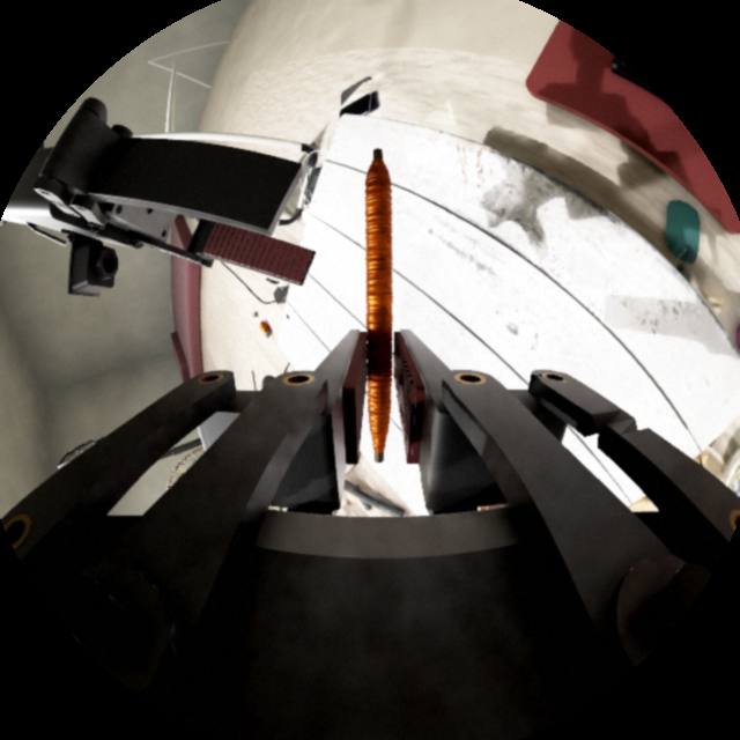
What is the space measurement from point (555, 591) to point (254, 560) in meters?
0.02

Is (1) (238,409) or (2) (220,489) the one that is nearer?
(2) (220,489)

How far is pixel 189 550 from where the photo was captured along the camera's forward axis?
0.01 meters

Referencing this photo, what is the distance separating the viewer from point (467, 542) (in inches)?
0.81

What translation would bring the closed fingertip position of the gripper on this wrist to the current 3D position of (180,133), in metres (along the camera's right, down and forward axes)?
(-0.602, -0.740, 0.359)

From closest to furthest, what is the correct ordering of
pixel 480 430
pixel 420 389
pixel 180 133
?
pixel 480 430, pixel 420 389, pixel 180 133

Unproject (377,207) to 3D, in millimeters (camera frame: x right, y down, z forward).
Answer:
(3, -73, 108)

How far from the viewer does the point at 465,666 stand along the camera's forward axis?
1.0 centimetres

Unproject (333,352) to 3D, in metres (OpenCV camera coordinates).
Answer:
(-0.012, -0.006, 0.087)

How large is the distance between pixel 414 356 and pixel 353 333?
42mm

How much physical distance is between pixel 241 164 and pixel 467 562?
9.3 cm

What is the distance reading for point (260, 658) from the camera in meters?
0.01

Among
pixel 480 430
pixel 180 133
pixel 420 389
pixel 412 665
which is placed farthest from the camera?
pixel 180 133

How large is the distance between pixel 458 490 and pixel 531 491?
1.31 inches

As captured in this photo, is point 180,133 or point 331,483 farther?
point 180,133

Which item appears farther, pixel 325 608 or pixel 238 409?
pixel 238 409

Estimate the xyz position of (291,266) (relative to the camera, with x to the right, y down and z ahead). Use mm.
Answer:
(-46, -61, 151)

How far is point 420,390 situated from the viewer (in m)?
0.06

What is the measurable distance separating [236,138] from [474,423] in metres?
1.01

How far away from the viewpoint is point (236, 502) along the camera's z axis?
0.78 inches

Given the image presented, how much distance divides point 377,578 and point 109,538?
0.03m

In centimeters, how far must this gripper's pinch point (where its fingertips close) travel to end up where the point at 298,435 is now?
9.3

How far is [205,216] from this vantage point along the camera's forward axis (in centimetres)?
5.8

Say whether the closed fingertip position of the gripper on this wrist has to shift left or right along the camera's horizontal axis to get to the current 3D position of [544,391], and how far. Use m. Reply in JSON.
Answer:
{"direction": "right", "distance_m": 0.028}

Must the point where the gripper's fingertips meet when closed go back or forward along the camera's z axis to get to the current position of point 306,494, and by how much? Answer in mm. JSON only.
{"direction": "back", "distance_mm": 75}

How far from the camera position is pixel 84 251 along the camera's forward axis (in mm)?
78

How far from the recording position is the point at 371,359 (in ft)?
0.40
